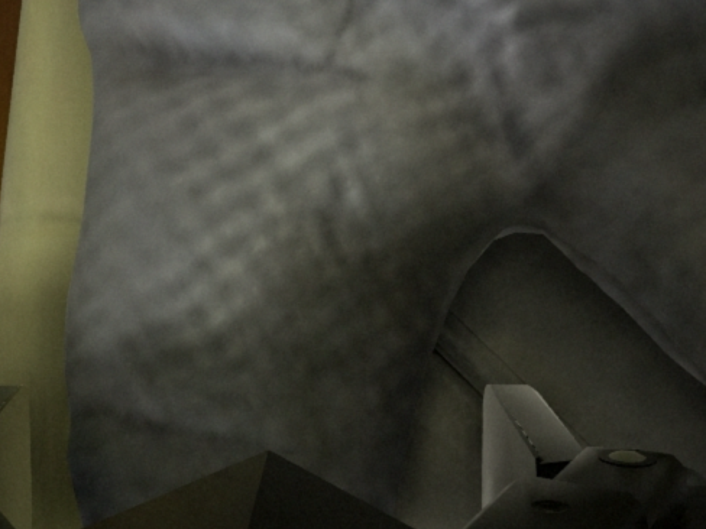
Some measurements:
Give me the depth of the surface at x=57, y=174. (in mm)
201 millimeters

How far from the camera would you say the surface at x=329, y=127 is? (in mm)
159 millimeters

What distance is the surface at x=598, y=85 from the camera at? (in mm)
157 millimeters

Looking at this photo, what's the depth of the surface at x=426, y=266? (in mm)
160 millimeters

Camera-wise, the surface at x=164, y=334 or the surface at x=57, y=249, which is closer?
The surface at x=164, y=334

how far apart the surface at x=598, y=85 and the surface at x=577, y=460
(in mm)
49 millimeters

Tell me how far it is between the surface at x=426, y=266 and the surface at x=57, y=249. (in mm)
66 millimeters

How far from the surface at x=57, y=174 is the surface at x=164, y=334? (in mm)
54 millimeters

